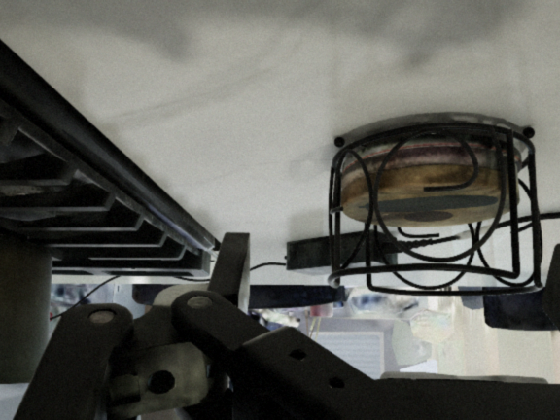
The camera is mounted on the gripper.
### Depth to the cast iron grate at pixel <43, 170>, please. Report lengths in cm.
31.4 cm

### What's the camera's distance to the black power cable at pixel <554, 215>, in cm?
46.3 cm

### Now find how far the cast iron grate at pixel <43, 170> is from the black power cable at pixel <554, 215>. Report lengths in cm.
38.8 cm

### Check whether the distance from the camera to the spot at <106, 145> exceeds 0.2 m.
yes

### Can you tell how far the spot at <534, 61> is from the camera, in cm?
23.6 cm

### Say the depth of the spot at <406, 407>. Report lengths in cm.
8.1 cm

